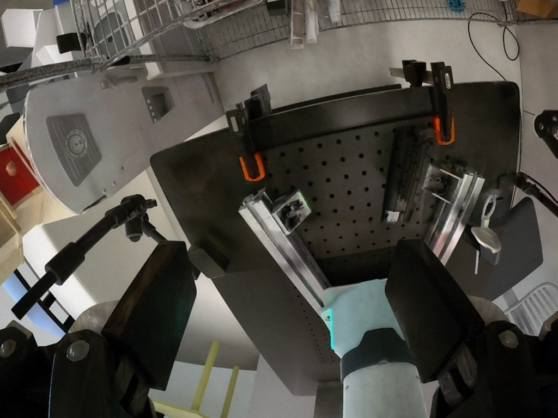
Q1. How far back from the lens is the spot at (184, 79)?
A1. 74.9 centimetres

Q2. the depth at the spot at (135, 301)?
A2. 4.6 centimetres

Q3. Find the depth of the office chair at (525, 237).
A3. 65.4 centimetres

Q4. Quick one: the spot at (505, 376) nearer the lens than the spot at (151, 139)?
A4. yes

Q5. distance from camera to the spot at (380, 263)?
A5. 41.2 centimetres

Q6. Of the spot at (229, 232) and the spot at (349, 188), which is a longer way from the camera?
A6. the spot at (229, 232)

